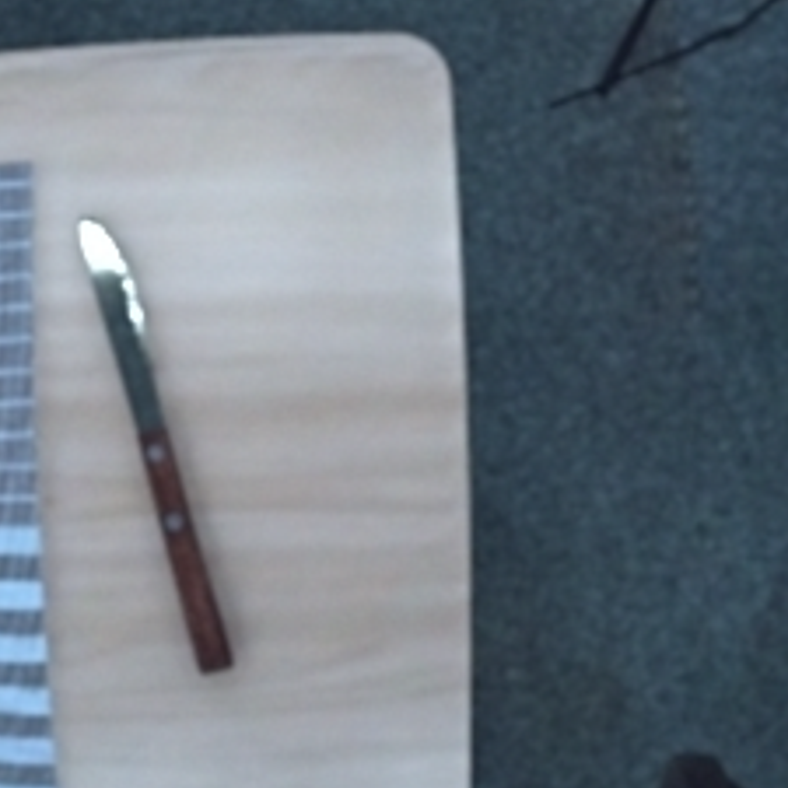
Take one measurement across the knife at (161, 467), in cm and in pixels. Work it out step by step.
Actual span ≈ 18.4 cm
Opposite edges: (93, 221), (218, 671)
Apparent span = √((218 − 93)² + (671 − 221)²) = 467 px
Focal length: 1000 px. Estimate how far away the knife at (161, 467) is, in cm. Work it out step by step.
Distance from the camera = focal length × actual span / apparent span = 1000 × 18.4 / 467 = 39.4 cm
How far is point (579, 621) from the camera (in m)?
1.039
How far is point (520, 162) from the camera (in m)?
1.066
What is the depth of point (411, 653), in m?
0.384
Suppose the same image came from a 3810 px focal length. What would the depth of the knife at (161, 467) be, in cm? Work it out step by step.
Distance from the camera = focal length × actual span / apparent span = 3810 × 18.4 / 467 = 150.1 cm
